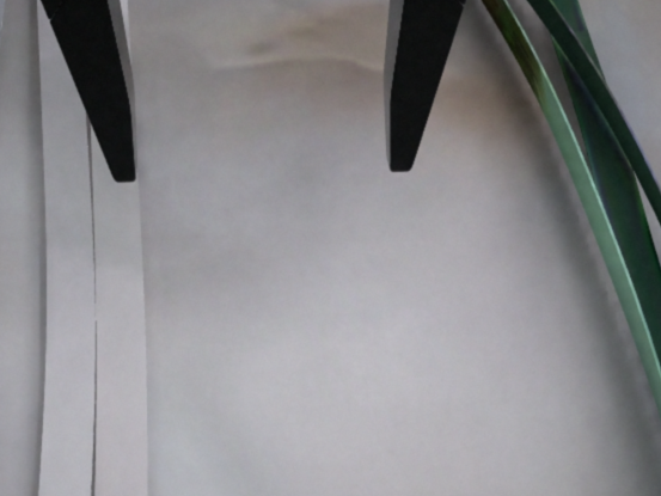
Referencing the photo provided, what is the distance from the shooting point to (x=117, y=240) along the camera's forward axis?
0.45 meters

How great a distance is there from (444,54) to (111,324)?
0.09 m

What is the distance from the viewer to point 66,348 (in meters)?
0.43

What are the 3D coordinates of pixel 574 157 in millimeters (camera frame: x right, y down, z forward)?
(51, -19, 463)

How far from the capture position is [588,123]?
481 millimetres

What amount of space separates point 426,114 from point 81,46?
63 mm

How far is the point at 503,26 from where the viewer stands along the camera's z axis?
502 mm

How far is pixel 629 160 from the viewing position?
1.538ft

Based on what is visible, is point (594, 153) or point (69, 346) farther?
point (594, 153)

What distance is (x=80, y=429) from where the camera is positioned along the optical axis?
1.361ft

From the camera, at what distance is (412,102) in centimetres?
39.9

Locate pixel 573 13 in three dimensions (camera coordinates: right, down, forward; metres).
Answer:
(0.056, -0.054, 0.510)

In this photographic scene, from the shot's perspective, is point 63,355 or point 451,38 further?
point 63,355

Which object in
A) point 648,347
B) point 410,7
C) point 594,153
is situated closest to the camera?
point 410,7

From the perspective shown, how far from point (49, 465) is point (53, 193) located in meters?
0.08

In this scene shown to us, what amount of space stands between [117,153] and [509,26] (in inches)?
5.08

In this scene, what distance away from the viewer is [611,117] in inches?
18.73
